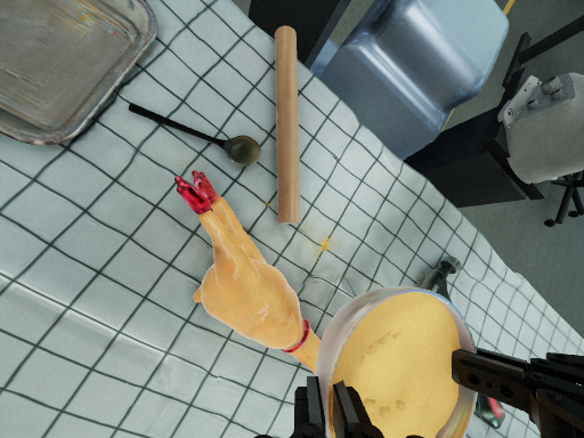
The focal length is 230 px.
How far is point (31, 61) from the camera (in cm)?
21.3
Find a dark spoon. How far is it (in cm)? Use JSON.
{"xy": [249, 154], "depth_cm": 27.2}
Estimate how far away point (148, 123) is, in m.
0.243
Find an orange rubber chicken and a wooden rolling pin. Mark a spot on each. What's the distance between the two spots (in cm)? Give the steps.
Orange rubber chicken: at (244, 275), depth ~ 19.3 cm
Wooden rolling pin: at (290, 91), depth ~ 27.5 cm
Gap across the image ~ 20.0 cm
Depth gap = 27.5 - 19.3 = 8.2 cm
Straight-line distance = sqrt(gap across the image**2 + depth gap**2) = sqrt(20.0**2 + 8.2**2) = 21.6 cm
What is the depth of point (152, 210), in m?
0.238
